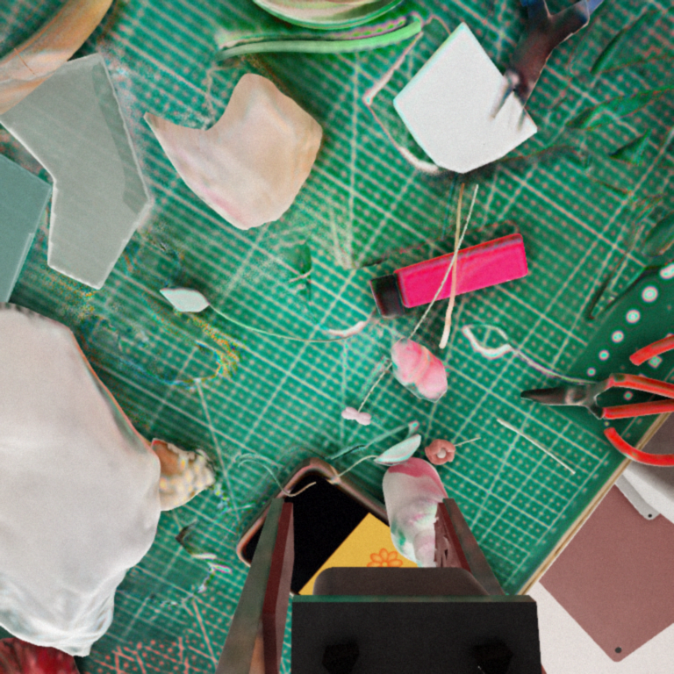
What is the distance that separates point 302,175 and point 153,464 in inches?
6.29

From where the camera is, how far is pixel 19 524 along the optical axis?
22.5 cm

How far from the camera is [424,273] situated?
0.750 ft

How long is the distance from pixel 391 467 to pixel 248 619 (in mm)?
164

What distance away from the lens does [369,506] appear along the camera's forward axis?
251 mm

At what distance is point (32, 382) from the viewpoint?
0.724 ft

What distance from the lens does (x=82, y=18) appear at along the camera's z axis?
205 mm

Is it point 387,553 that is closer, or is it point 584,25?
point 584,25

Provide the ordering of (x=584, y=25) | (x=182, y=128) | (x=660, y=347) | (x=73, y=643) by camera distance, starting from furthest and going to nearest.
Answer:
1. (x=73, y=643)
2. (x=660, y=347)
3. (x=584, y=25)
4. (x=182, y=128)

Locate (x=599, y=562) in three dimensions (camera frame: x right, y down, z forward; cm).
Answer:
(44.1, 37.7, 75.1)

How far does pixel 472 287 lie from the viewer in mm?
230

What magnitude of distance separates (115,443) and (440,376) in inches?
6.53

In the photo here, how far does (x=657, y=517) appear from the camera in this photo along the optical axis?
73.7cm

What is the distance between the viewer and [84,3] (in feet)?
0.667

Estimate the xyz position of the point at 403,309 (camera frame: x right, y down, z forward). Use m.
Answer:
(0.034, -0.014, 0.232)

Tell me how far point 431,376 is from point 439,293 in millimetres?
43

